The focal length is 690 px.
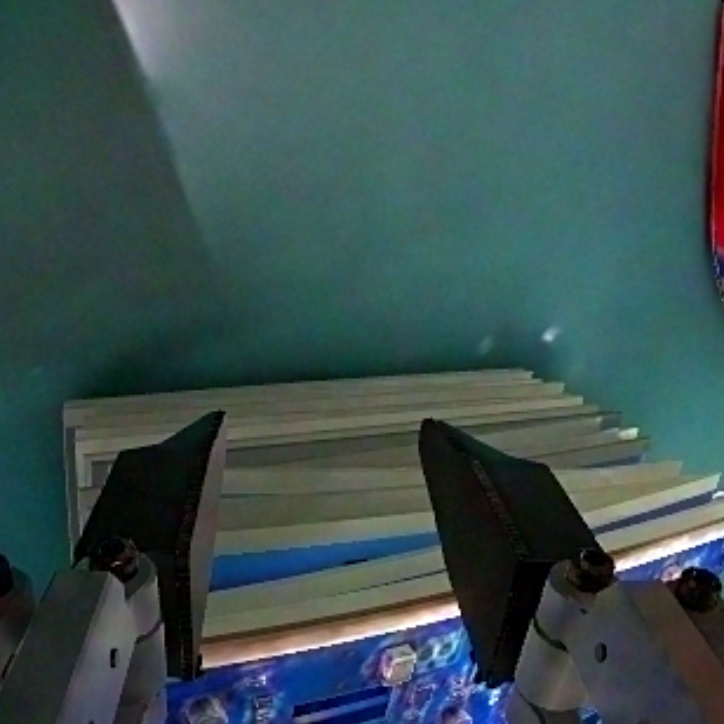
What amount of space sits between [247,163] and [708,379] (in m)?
0.272

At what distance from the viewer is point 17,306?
0.555 feet

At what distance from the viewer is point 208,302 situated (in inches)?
7.72

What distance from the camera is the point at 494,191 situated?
23.2 centimetres

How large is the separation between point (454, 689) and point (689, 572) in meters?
0.076

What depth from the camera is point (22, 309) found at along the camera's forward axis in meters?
0.170

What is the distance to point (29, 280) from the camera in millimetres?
169

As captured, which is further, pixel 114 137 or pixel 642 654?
pixel 114 137

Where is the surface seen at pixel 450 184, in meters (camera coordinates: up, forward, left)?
(0.059, 0.223, -0.030)

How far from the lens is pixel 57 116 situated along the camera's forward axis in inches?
6.25

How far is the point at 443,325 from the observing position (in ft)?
0.787

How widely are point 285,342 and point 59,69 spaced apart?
0.105 meters

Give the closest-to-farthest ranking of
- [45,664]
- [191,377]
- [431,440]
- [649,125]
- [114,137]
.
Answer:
[45,664] → [431,440] → [114,137] → [191,377] → [649,125]

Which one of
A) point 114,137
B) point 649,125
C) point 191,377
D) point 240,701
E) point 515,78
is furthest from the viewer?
point 649,125

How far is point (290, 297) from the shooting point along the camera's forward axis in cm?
20.8

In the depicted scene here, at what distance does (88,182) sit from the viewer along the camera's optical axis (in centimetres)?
16.8

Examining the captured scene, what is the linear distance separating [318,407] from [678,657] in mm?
153

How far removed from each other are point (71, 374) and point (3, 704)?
6.21 inches

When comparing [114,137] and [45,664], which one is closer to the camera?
[45,664]

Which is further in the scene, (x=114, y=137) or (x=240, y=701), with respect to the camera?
(x=114, y=137)

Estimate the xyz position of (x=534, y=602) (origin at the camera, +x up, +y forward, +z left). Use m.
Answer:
(-0.029, 0.079, -0.022)

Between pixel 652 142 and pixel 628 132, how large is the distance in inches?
0.64

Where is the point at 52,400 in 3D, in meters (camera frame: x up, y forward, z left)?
(-0.010, 0.182, 0.088)
